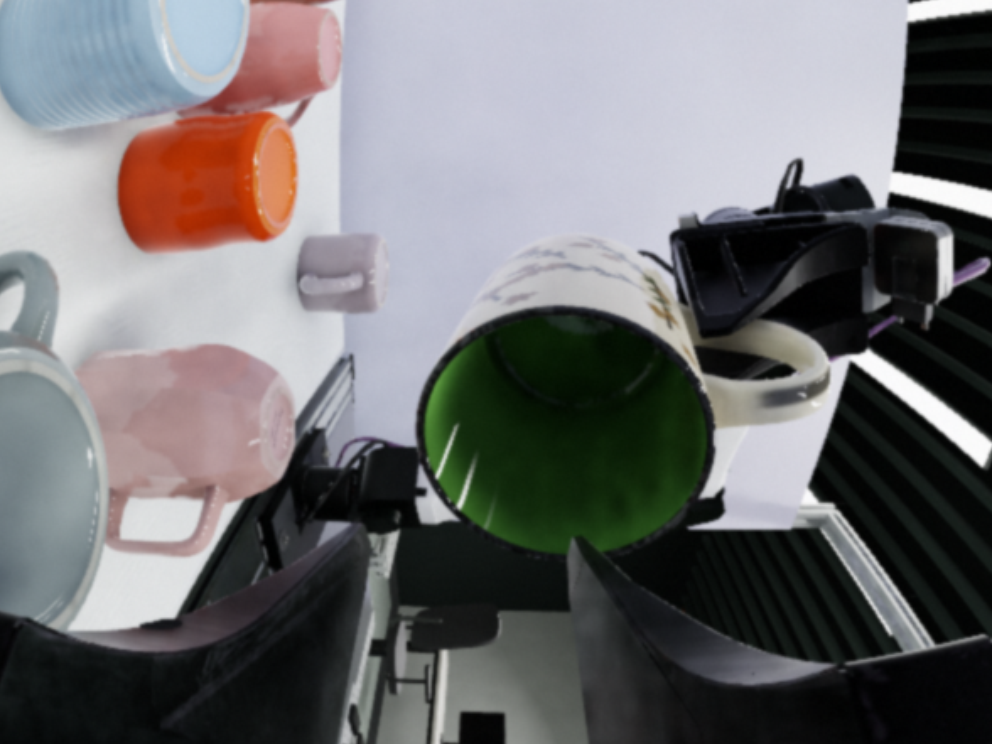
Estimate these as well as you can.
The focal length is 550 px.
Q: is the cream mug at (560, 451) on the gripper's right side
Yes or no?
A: Yes.
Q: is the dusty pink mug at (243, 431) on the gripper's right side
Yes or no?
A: No.
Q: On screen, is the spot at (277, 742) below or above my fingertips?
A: Below.
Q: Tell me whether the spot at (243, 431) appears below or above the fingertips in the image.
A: Above.
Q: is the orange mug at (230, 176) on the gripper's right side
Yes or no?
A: No.
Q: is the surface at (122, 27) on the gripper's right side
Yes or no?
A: No.
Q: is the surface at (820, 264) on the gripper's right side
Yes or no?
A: Yes.
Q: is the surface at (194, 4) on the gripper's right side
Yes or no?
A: No.
